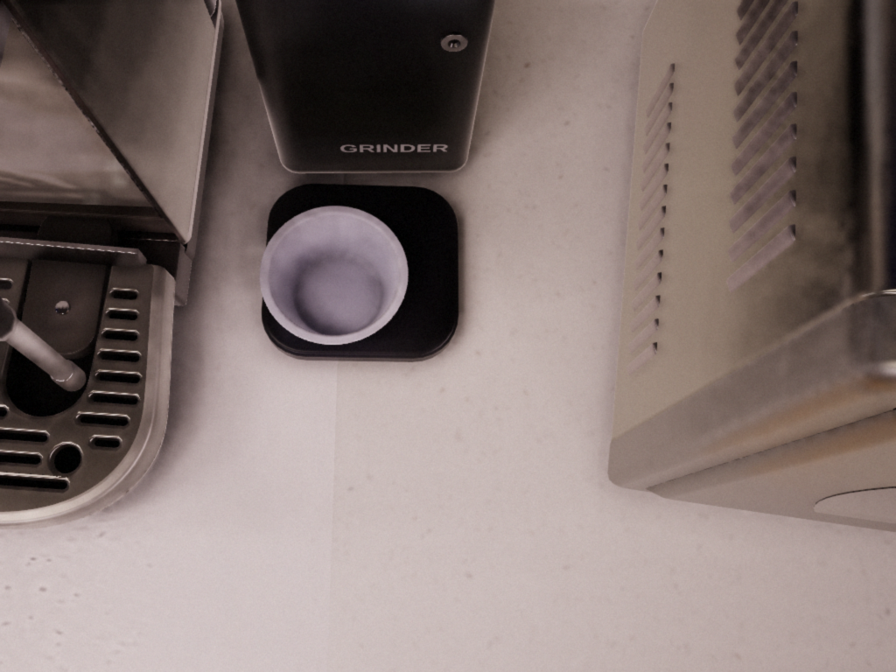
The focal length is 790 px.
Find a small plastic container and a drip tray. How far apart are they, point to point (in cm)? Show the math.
Small plastic container: at (324, 260), depth: about 45.5 cm
Drip tray: at (86, 505), depth: about 38.3 cm
Difference across the image: about 16.2 cm
Depth difference = 45.5 - 38.3 = 7.2 cm
Total distance = sqrt(difference across the image^2 + depth difference^2) = sqrt(16.2^2 + 7.2^2) = 17.7 cm
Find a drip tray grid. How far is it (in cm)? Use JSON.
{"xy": [55, 425], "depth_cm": 39.1}
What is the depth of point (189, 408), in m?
0.44
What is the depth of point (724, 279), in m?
0.30
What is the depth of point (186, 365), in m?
0.45
